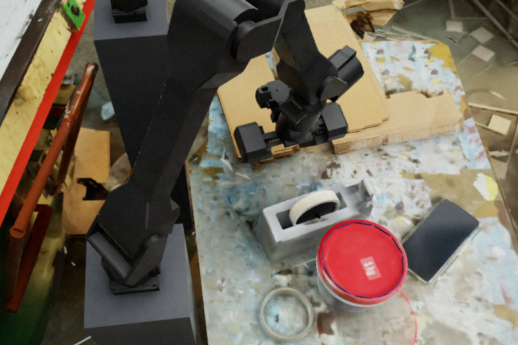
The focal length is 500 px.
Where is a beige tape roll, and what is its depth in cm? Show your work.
Pixel: (281, 339)
Endpoints: (260, 306), (311, 323)
Span in the image = sqrt((311 - 260)^2 + (323 - 306)^2) = 54 px
True span ≈ 8.4 cm
Distance = focal length * true span / span in the image = 500 * 8.4 / 54 = 77.8 cm
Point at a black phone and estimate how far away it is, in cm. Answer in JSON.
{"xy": [435, 231], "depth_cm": 88.7}
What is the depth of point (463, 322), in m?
0.811
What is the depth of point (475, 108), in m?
1.944
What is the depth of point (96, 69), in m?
1.072
